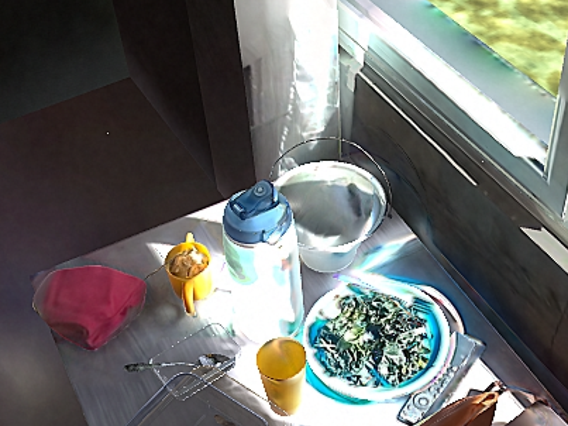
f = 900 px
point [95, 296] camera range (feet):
5.1
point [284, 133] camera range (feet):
5.9
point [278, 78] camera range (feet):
5.6
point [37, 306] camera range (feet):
5.1
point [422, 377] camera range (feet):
4.5
